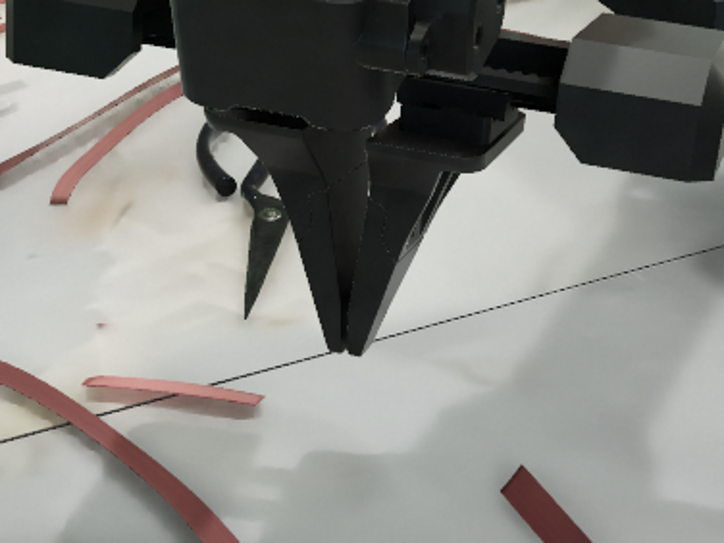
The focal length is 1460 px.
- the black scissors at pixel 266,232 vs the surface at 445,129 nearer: The surface at 445,129
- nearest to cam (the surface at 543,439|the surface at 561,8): The surface at 543,439
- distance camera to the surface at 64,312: 54.6 cm
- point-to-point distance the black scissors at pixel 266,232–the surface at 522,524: 18.6 cm
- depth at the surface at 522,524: 43.5 cm
